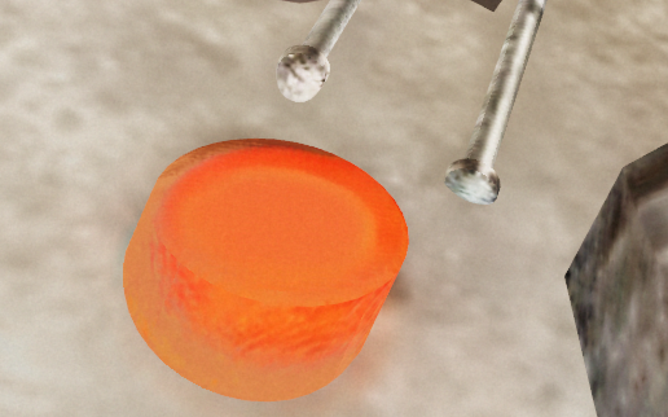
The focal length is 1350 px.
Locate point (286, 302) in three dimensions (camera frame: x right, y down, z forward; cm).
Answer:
(-0.6, 1.2, 17.9)

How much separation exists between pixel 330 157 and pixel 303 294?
32mm

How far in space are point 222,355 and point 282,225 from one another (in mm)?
20

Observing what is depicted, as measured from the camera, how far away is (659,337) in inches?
6.98

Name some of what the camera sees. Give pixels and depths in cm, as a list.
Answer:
- orange bottle cap [225, 285]: 18.1 cm
- long metal fastener [299, 65]: 22.8 cm

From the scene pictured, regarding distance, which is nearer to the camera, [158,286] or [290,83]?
[158,286]

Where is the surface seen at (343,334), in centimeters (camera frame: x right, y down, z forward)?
(0.1, 1.8, 18.8)

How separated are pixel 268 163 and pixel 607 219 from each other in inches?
1.99

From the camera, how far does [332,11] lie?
24.0 cm

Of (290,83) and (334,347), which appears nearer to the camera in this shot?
(334,347)

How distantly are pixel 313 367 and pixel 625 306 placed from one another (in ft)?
0.15

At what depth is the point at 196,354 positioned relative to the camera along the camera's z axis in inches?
7.46

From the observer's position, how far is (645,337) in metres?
0.18

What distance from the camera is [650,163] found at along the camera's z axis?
0.617 feet

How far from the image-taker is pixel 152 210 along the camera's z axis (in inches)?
7.57

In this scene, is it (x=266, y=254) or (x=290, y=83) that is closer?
(x=266, y=254)

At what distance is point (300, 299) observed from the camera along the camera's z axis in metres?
0.18

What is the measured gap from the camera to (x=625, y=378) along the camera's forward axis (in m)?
0.19
